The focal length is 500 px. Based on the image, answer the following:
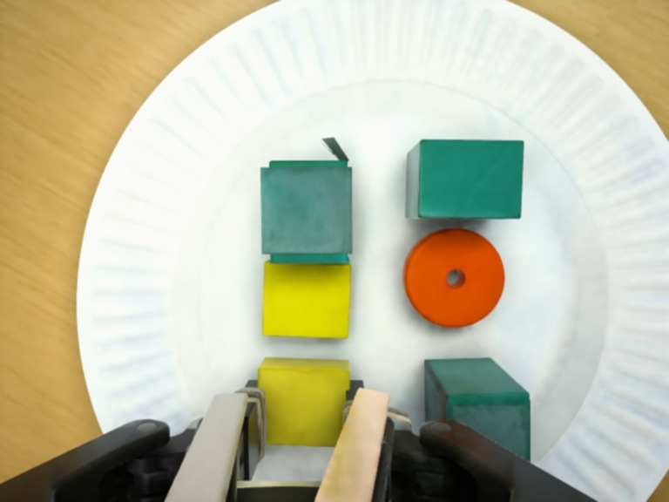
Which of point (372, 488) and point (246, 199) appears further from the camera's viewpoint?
point (246, 199)

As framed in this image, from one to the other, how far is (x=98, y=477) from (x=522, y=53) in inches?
7.26

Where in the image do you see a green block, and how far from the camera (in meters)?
(448, 173), 0.158 meters

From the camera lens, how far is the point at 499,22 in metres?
0.175

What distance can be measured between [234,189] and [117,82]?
60 mm

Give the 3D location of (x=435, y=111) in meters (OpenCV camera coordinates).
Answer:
(0.038, -0.052, 0.188)

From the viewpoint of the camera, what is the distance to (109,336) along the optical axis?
0.594 ft

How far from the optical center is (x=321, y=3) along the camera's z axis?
173mm

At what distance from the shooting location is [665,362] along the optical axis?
0.584 ft

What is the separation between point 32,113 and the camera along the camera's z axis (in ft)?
0.627

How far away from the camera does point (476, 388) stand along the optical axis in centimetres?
16.0

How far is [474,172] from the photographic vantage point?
0.158 metres

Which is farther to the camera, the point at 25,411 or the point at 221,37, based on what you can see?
the point at 25,411

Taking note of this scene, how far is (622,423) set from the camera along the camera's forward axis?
179 millimetres

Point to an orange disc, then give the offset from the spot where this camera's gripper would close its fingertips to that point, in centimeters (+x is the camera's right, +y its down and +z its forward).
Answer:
[432, 258], offset (4.7, -5.6, -0.7)

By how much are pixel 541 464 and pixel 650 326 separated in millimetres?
63

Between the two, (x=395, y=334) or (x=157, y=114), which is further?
(x=395, y=334)

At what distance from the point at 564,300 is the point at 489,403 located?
0.207ft

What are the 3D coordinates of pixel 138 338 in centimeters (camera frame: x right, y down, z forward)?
(-7.2, 3.2, 18.4)
